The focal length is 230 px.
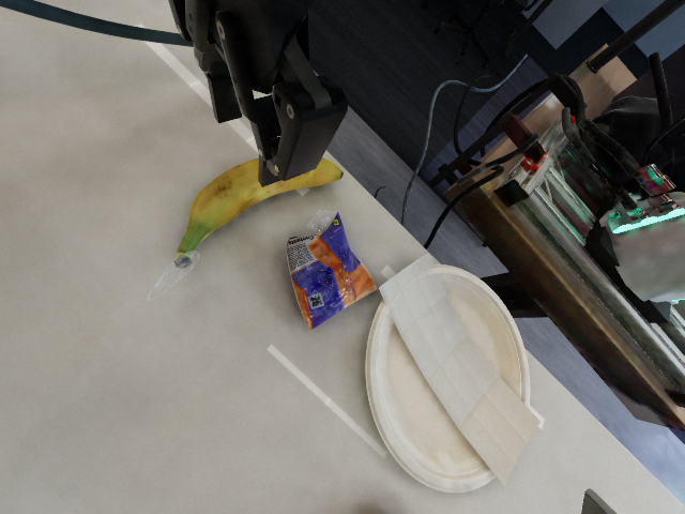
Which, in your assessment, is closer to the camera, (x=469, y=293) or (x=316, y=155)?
(x=316, y=155)

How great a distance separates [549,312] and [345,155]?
1.284 meters

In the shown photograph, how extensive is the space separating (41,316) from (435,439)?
0.367 meters

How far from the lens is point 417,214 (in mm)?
1477

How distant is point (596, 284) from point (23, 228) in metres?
0.714

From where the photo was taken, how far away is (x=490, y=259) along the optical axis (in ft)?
5.176

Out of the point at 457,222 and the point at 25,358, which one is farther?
the point at 457,222

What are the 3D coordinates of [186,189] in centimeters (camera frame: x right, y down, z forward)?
(-16.0, -7.0, 23.2)

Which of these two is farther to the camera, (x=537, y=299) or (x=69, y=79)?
(x=537, y=299)

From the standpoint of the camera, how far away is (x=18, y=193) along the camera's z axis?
0.189 m

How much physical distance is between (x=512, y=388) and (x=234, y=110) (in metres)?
0.424

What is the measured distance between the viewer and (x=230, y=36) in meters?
0.100

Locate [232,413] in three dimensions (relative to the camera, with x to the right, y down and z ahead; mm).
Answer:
(-94, 134, 194)

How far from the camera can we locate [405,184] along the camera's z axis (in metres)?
1.514

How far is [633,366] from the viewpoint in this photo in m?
0.397

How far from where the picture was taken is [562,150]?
445 millimetres

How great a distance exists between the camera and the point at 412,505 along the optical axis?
219 millimetres
